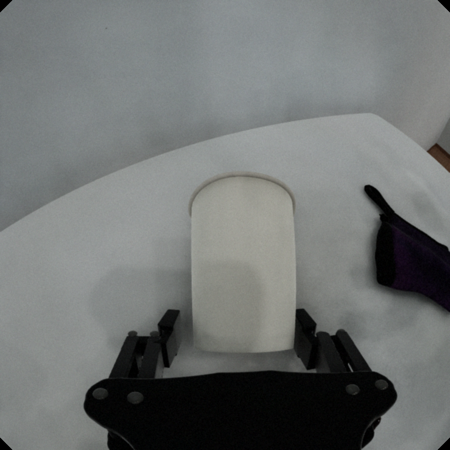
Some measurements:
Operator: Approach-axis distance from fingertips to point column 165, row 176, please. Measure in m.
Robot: ~0.108 metres
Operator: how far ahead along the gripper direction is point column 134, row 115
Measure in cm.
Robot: ~9.8 centimetres
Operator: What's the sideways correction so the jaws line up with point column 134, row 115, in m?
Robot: 0.104 metres left
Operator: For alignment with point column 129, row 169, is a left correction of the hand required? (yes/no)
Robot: yes
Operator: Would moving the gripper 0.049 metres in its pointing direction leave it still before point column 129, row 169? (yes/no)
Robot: yes
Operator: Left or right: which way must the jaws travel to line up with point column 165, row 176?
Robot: left
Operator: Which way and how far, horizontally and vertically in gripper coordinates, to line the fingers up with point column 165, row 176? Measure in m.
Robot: 0.067 metres left, 0.100 metres up
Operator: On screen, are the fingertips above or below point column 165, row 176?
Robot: below
